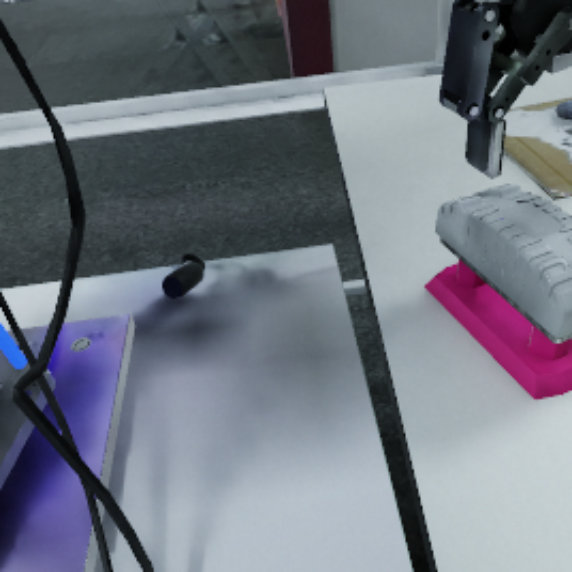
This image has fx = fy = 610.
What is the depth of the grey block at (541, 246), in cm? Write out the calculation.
True size: about 7.2 cm
Edges: (499, 294), (569, 215)
Size in pixels = sqrt((569 - 499)^2 + (294 - 215)^2) = 106 px
Depth = focal length * true size / size in pixels = 610 * 7.2 / 106 = 41.4 cm
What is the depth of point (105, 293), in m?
0.54
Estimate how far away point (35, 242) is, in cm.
198.5
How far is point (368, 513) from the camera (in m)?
0.35
